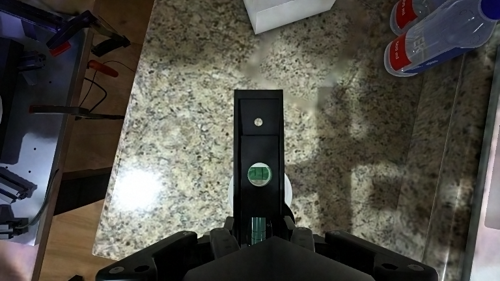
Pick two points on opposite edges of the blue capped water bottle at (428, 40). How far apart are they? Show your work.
True size ≈ 14.3 cm
Endpoints: (384, 63), (483, 13)
Size in pixels = √((483 - 384)² + (63 - 13)²) = 111 px
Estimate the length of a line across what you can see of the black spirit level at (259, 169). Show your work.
True size ≈ 3.9 cm
Endpoints: (233, 169), (284, 169)
Size in pixels = 284 - 233 = 51 px
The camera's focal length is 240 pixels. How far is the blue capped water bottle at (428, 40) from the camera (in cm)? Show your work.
Depth = focal length · true size / size in pixels = 240 · 14.3 / 111 = 30.9 cm
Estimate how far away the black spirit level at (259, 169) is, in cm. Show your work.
Depth = focal length · true size / size in pixels = 240 · 3.9 / 51 = 18.4 cm
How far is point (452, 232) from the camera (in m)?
0.29
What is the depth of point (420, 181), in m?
0.36
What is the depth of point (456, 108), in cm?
31.6
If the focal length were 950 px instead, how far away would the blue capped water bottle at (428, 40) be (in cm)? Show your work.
Depth = focal length · true size / size in pixels = 950 · 14.3 / 111 = 122.4 cm
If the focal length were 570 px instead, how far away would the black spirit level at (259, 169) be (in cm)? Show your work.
Depth = focal length · true size / size in pixels = 570 · 3.9 / 51 = 43.6 cm
